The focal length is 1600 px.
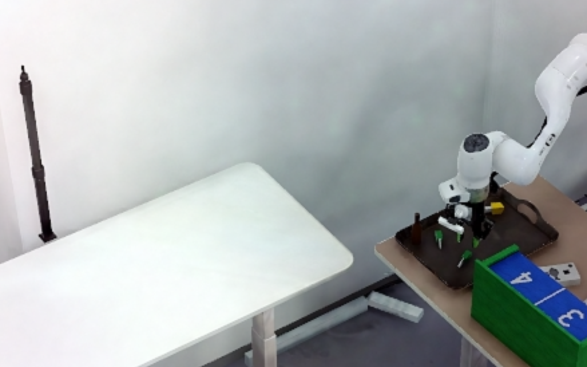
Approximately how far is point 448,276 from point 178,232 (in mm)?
781

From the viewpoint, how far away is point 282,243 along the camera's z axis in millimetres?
4506

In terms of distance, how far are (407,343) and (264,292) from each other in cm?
123.1

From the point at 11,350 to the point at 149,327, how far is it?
36.5 centimetres

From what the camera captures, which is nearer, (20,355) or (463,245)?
(20,355)

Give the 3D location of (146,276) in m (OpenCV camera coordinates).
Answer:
(-0.406, 0.256, 4.406)

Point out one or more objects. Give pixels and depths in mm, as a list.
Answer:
- rack (528,339): 4072 mm

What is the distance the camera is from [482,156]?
415.8 cm

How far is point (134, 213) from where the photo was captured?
15.143 ft

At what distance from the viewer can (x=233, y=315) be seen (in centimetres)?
428.1

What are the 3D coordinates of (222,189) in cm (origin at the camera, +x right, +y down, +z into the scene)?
(-20.8, 1.8, 469.5)

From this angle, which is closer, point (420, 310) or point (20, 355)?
point (20, 355)

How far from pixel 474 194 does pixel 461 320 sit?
1.106ft

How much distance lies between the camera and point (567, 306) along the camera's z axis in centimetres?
404.7

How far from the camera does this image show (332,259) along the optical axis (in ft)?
14.60

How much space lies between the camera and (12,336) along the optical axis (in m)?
4.23

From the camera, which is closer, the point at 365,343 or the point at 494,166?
the point at 494,166

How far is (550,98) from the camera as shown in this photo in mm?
4220
